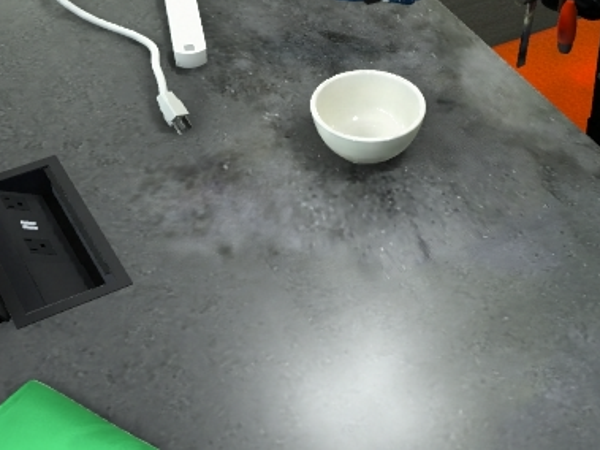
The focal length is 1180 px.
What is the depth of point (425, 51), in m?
1.545
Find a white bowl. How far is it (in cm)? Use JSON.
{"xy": [345, 122], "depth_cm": 139.7}
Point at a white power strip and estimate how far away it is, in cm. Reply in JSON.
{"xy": [179, 10], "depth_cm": 152.6}
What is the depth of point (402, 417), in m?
1.078
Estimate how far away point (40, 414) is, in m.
1.023
